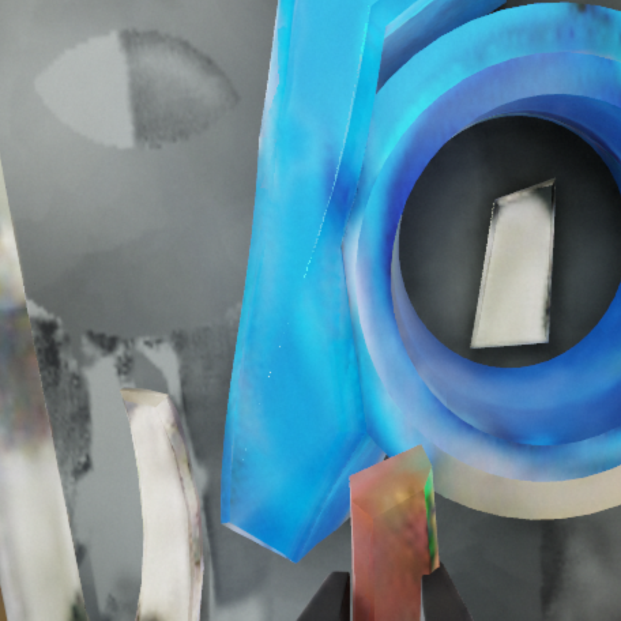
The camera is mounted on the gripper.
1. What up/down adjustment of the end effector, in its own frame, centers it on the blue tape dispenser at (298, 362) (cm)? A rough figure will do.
up by 2 centimetres
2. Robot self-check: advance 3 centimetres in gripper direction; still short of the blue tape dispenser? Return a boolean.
true
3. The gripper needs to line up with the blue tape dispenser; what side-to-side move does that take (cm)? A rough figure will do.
left by 2 centimetres
